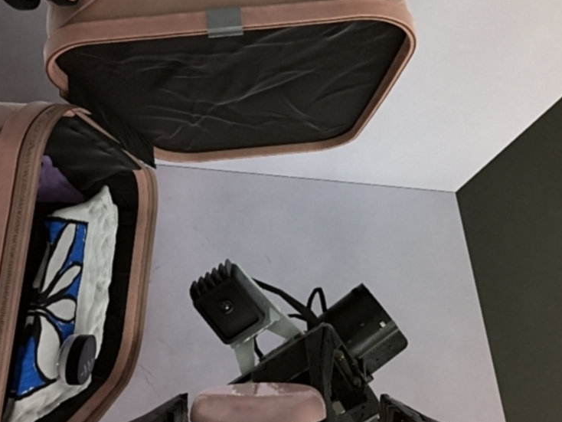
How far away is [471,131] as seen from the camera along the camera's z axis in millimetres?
776

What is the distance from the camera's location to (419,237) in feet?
3.02

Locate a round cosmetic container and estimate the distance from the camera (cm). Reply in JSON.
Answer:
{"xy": [60, 381], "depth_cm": 41.2}

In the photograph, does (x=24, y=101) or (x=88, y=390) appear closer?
(x=24, y=101)

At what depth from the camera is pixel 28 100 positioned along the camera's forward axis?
46.7cm

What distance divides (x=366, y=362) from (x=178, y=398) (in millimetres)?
236

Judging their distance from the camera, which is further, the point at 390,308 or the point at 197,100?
the point at 390,308

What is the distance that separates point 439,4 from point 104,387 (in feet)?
2.70

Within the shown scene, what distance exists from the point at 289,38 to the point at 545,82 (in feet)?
1.89

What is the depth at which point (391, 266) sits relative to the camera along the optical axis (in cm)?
87.3

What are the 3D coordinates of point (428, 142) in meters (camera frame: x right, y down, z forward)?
(0.353, -0.163, 0.813)

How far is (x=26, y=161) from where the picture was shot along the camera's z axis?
287 millimetres

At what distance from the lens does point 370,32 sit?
0.37 metres

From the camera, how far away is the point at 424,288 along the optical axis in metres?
0.86

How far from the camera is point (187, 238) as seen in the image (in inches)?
32.91

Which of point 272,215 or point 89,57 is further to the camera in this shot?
point 272,215

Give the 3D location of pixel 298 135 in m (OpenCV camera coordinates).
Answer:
(0.034, -0.151, 0.677)

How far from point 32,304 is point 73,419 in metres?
0.20
